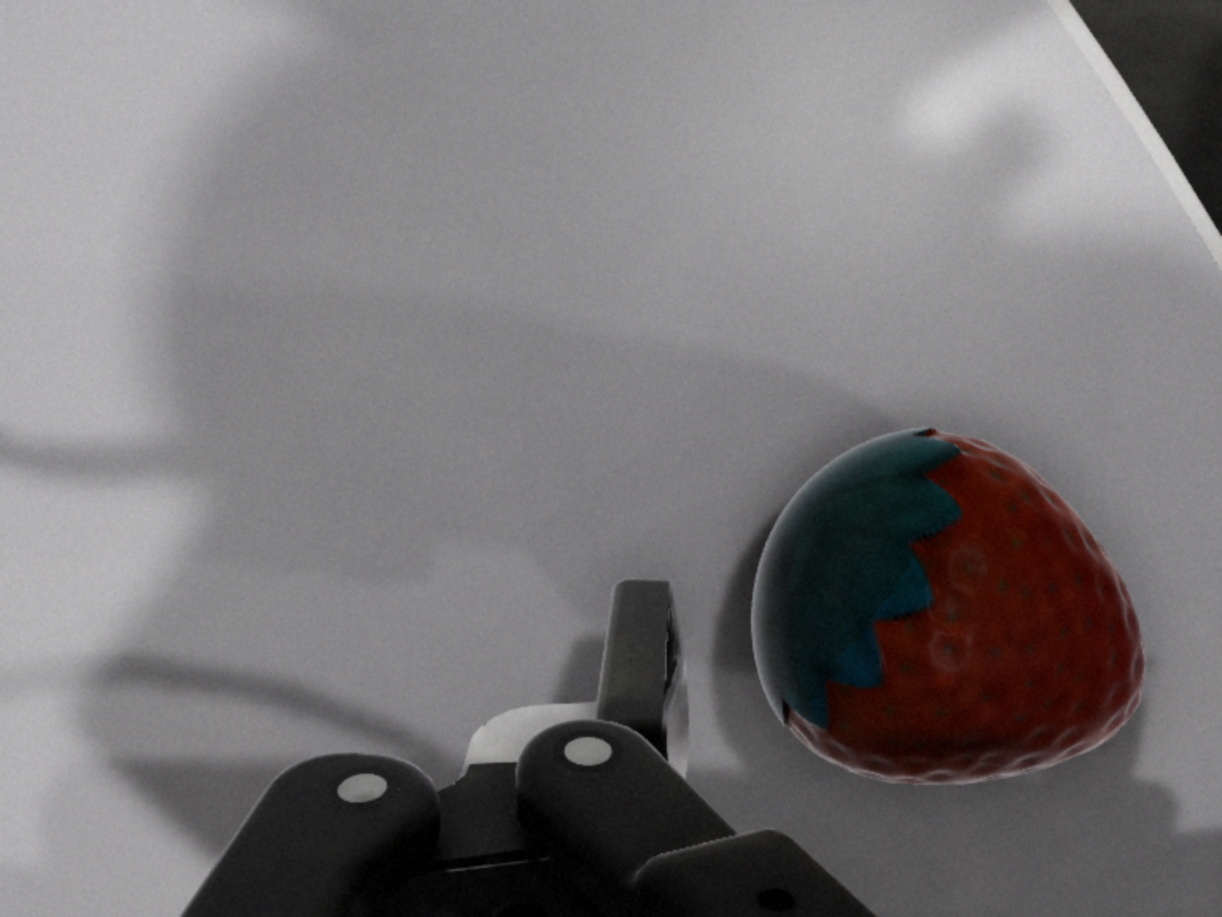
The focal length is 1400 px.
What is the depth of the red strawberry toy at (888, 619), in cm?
16.2
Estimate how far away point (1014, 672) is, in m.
0.15
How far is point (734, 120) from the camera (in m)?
0.18
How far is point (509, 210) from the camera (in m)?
0.18
